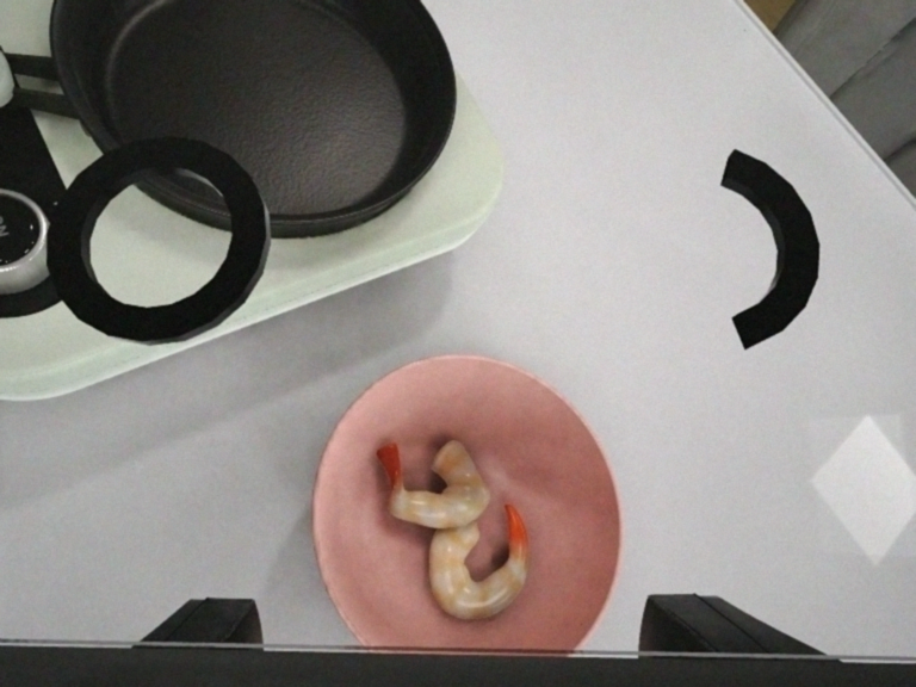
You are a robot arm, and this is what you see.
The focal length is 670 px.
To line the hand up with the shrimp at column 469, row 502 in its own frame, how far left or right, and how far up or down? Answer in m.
right: 0.007 / down: 0.032
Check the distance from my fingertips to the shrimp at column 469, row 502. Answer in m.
0.165
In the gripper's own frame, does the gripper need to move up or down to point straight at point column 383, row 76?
up
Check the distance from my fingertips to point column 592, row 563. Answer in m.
0.173
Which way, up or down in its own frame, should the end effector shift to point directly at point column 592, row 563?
down
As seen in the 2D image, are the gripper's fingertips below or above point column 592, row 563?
below
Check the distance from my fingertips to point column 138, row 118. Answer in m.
0.255
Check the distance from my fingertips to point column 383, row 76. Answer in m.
0.282
